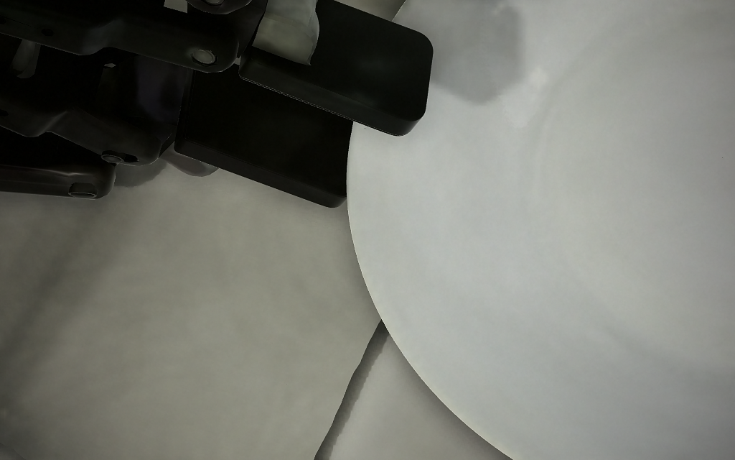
The straight-line distance between the surface at column 80, row 236 and the surface at column 200, row 122 is 4.6 centimetres.
The camera is separated from the surface at column 640, row 44 by 53.3 centimetres.
From the lens, the surface at column 337, row 176 is about 50.4 centimetres away.
The distance between the lens and the surface at column 200, row 122 is 49.5 centimetres.
From the viewpoint of this photo, the surface at column 545, row 74 is 52.8 centimetres away.
The estimated depth of the surface at column 222, row 240 from the camera is 51.9 centimetres.
